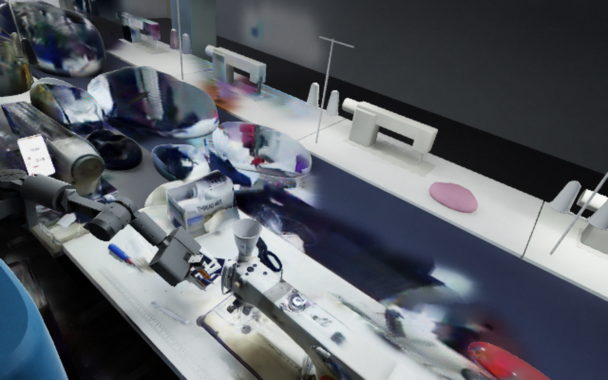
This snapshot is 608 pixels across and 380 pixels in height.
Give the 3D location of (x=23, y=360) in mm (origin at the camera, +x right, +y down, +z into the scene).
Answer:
(-331, 201, 422)

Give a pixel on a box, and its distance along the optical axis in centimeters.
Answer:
(196, 204), 119.1 centimeters

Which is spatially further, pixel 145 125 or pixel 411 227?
pixel 145 125

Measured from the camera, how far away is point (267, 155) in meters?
1.617

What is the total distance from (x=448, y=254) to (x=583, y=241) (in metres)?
0.632

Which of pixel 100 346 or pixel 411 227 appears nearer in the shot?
pixel 411 227

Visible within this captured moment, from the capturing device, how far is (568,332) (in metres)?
1.120

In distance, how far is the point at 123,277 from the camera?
3.469 ft

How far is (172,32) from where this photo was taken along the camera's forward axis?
2325 millimetres

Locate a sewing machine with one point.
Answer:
(272,351)

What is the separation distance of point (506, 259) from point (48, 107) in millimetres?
2087

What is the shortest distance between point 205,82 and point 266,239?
64.42 inches

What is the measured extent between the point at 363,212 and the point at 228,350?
799 mm

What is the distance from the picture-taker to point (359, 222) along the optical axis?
1441 millimetres

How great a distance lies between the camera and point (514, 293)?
123.1 cm

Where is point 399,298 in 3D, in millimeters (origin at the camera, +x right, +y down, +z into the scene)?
(306, 348, 1145)

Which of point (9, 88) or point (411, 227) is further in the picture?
point (9, 88)

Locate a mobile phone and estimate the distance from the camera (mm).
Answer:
[31,154], 1095 mm

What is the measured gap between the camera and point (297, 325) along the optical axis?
76.6 centimetres

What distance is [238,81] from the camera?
102.39 inches
